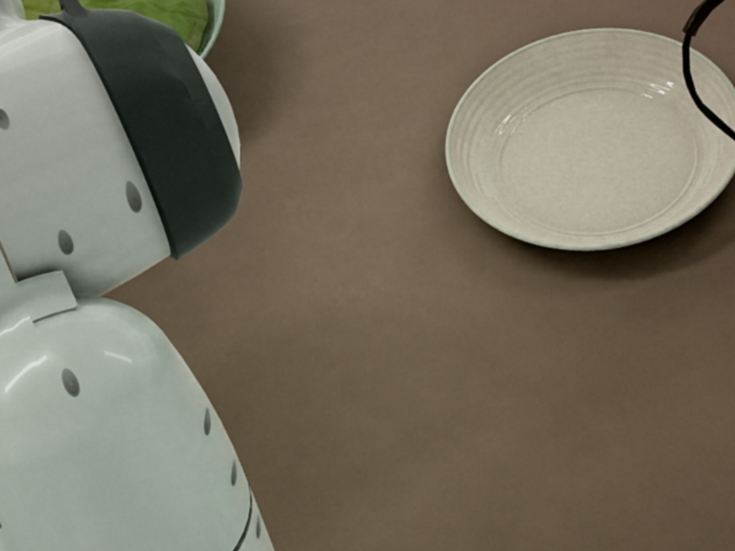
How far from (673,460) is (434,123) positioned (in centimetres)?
33.5

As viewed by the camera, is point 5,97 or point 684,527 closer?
point 5,97

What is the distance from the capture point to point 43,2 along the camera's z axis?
1.719m

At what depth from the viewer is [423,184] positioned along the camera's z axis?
5.431ft

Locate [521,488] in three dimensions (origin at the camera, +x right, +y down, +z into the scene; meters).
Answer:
(0.094, 0.129, 1.483)

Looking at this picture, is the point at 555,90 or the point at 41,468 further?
the point at 555,90

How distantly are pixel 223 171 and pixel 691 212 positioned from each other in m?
0.637

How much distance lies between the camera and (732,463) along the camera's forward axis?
146.9 centimetres

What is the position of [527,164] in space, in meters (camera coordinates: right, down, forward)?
(0.108, -0.075, 1.646)

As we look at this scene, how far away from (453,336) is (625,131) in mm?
200

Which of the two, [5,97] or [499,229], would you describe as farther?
[499,229]

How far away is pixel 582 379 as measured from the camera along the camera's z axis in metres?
1.528

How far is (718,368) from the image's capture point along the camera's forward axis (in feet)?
4.976

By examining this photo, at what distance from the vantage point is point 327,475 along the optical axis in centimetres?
151.2

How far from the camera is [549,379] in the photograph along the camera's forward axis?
153.2 centimetres

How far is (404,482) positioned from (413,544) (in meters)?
0.047

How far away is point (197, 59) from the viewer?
1.000 m
